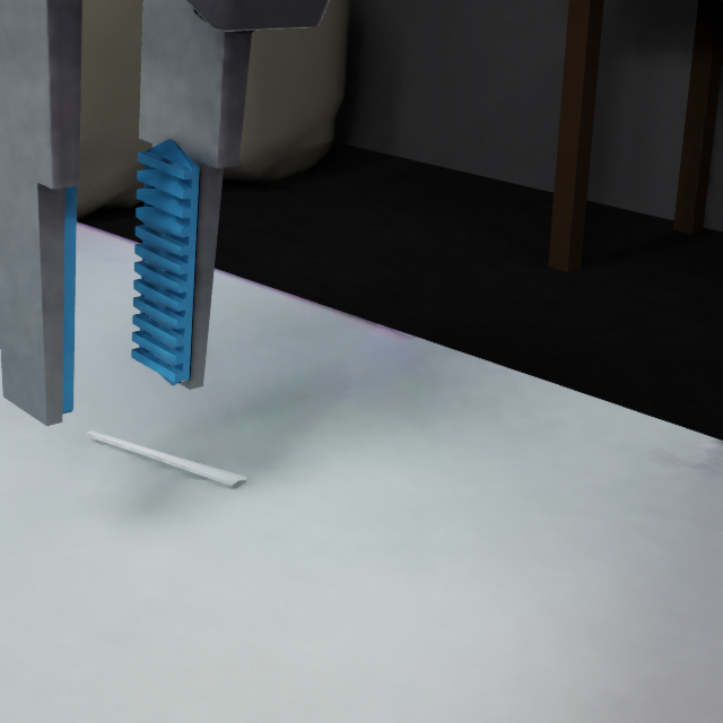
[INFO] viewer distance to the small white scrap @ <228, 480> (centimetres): 33.8
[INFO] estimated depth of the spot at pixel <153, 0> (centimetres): 27.9
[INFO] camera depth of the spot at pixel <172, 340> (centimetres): 29.0
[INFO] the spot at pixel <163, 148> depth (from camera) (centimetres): 28.4
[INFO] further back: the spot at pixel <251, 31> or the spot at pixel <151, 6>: spot at pixel <151, 6>
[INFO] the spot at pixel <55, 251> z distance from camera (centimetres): 26.1
